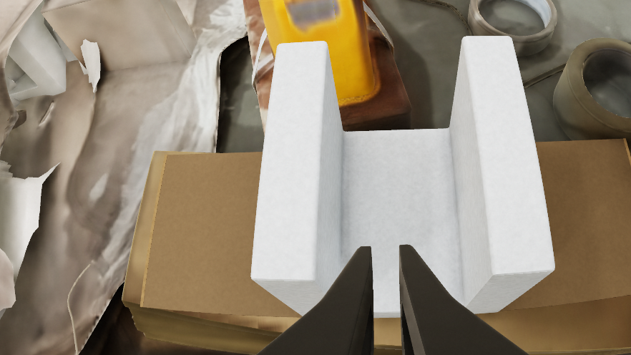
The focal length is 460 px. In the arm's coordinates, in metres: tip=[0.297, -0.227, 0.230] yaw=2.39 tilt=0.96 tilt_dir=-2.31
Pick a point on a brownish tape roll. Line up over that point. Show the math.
Brownish tape roll: pixel (576, 109)
Spot straight below the gripper: (392, 332)
Gap right in the picture ≈ 0.160 m
Gap up in the picture ≈ 0.164 m
Picture right, in the arm's axes = (cos(yaw), sin(yaw)) = (cos(2.39), sin(2.39)) = (-0.731, 0.683)
Picture up, in the arm's axes = (-sin(yaw), cos(yaw)) = (-0.683, -0.731)
Move = gap right * picture right + gap up * picture up = 0.160 * (-0.731, 0.683) + 0.164 * (-0.683, -0.731) = (-0.229, -0.011) m
Target = tip + move = (0.297, -0.227) + (-0.229, -0.011) = (0.068, -0.238) m
Distance to move = sqrt((-0.229)^2 + (-0.011)^2) = 0.229 m
Already lined up (within 0.02 m)? 0.229 >= 0.02, so no
